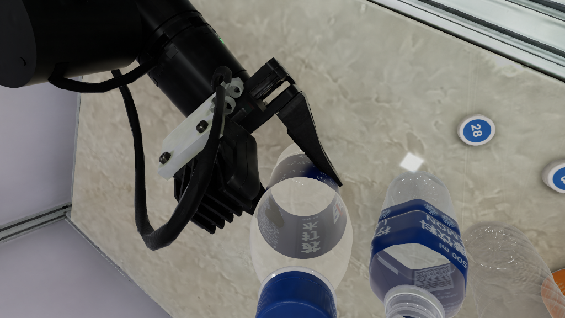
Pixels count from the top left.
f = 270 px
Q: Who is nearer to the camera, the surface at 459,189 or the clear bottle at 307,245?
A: The clear bottle at 307,245.
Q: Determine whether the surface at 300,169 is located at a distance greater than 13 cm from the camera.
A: yes
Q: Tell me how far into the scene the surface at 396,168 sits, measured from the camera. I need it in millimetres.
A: Approximately 325 mm.
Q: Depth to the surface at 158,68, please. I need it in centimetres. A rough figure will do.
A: Approximately 18 cm.
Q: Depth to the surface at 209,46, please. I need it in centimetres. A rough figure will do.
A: 18 cm or so.
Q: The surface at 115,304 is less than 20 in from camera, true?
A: no
